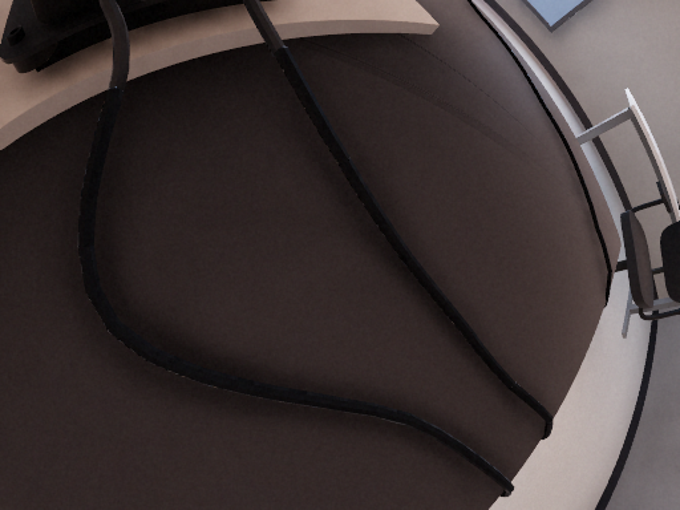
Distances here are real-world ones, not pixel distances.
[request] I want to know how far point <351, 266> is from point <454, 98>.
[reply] About 115 mm
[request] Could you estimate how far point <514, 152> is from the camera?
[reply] About 151 mm
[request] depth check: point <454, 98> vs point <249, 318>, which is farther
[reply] Point <454, 98>
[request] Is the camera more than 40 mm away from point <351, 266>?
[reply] Yep
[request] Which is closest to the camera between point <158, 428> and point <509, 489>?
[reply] Point <158, 428>
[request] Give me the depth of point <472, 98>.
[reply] About 147 mm
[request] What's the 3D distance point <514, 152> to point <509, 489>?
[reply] About 176 mm
